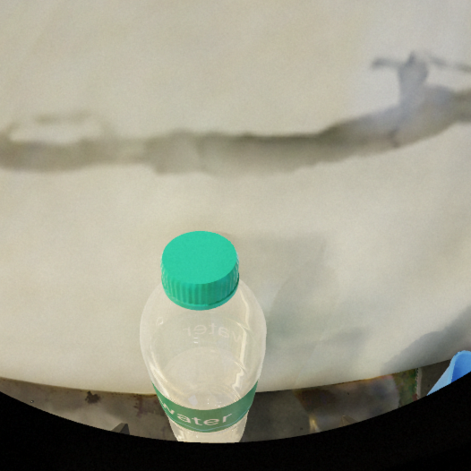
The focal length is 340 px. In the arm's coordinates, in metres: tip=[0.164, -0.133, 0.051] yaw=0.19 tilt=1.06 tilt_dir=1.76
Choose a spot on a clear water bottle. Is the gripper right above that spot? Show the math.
Clear water bottle: pixel (183, 363)
Where the gripper would land: below the picture
Gap right in the picture ≈ -0.020 m
Gap up in the picture ≈ 0.022 m
Picture right, in the arm's axes = (cos(yaw), sin(yaw)) = (cos(0.19), sin(0.19)) = (0.982, 0.189)
Picture up, in the arm's axes = (-sin(yaw), cos(yaw)) = (-0.189, 0.982)
Move = gap right × picture right + gap up × picture up = -0.020 × (0.982, 0.189) + 0.022 × (-0.189, 0.982) = (-0.024, 0.018) m
Goal = tip + move = (0.164, -0.133) + (-0.024, 0.018) = (0.140, -0.115) m
Length of the move = √((-0.024)² + 0.018²) = 0.030 m
Lined up (within 0.02 m)? 0.030 ≥ 0.02, so no
